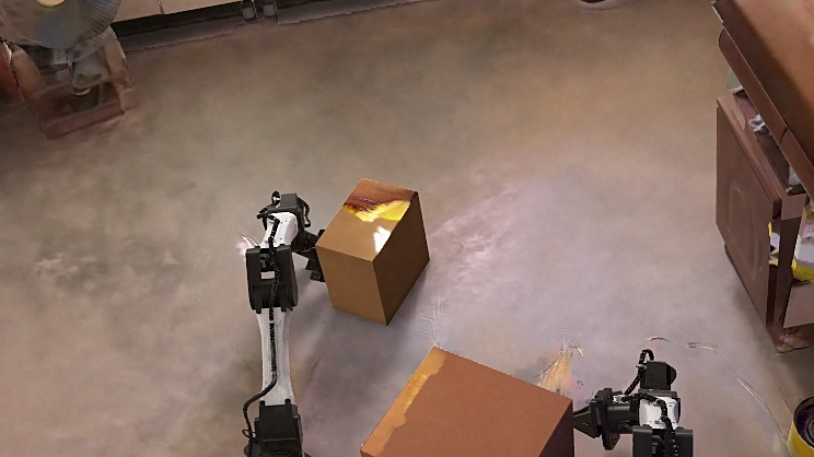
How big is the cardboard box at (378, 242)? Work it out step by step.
Actual size: about 32.9 cm
Endpoints: (336, 309), (412, 190)
Apparent size = sqrt((412 - 336)^2 + (309 - 190)^2) = 141 px
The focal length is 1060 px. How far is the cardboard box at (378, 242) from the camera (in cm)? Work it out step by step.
Distance from the camera = focal length * actual size / apparent size = 1060 * 32.9 / 141 = 247.3 cm
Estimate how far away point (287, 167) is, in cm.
283.7
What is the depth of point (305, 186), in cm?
277.3
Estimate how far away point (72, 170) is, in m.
2.97
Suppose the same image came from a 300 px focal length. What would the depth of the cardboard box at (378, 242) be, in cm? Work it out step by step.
Distance from the camera = focal length * actual size / apparent size = 300 * 32.9 / 141 = 70.0 cm
